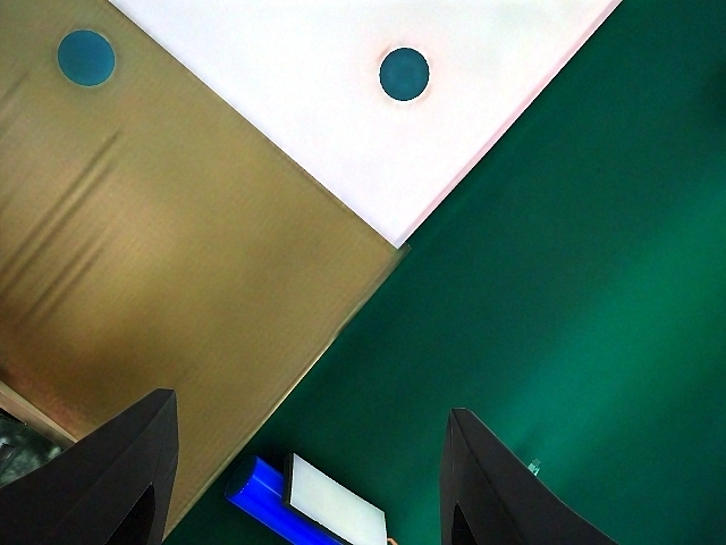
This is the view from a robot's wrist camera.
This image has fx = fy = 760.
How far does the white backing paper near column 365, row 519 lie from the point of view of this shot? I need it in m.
Roughly 0.319 m.
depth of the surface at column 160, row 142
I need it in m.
Roughly 0.253 m.
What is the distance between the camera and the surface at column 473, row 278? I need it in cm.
Roughly 31.1 cm.
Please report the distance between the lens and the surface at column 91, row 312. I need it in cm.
Roughly 26.5 cm.
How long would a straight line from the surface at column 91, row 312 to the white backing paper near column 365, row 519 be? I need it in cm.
Roughly 14.3 cm.
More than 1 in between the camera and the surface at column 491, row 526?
Yes.
